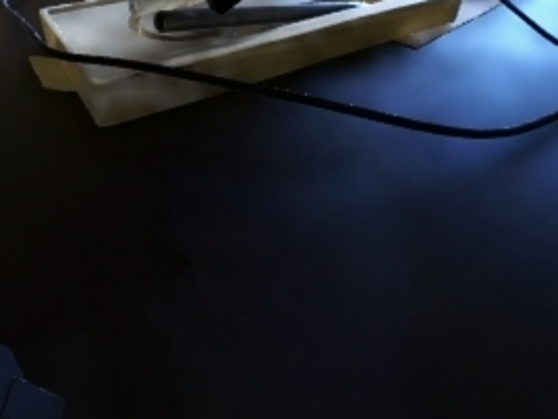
Prompt: Kindly provide the distance between the surface at 438,243 and the surface at 316,322. Answer in millimeters. Reply in plain English.
Response: approx 43mm

Prompt: Kindly provide the distance between the surface at 368,388 and the black cable seen at 295,96. Answer in millimeters. Reply in plain English.
Response: approx 81mm

Prompt: Kindly provide the distance between the surface at 391,393 and the surface at 69,191. Answer in millimeters. Reply in plain English.
Response: approx 95mm

Prompt: Kindly provide the distance between the surface at 500,75 and the surface at 426,206. Answer in millimeters. Reply in plain English.
Response: approx 108mm

Prompt: The surface at 368,388 or the black cable seen at 295,96, which one's closer? Reply in plain English.
Response: The surface at 368,388, by the look of it.

